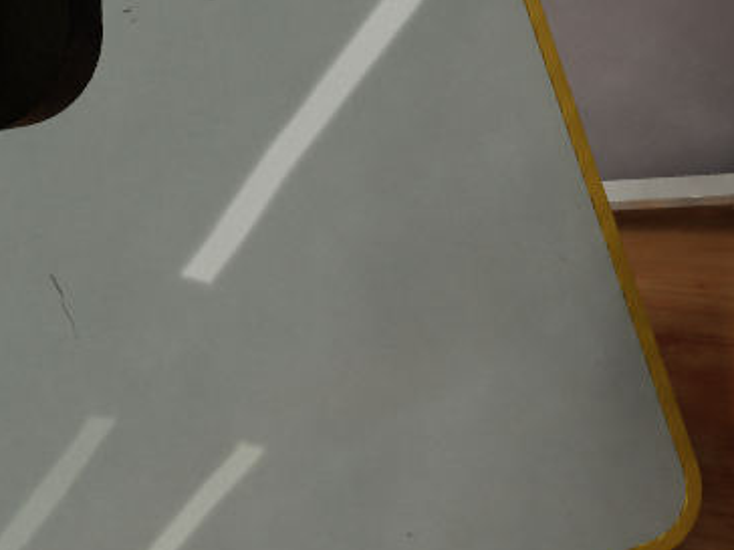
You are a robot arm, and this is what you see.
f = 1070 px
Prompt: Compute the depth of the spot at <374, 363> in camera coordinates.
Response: About 35.7 centimetres.

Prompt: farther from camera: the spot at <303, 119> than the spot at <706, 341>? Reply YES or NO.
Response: NO.

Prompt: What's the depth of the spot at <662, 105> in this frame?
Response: About 64.7 centimetres.

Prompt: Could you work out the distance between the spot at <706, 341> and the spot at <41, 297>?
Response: About 33.3 centimetres.

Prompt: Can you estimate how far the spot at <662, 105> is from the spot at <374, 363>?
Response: About 36.2 centimetres.

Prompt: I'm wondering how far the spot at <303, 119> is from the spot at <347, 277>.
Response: About 5.6 centimetres.

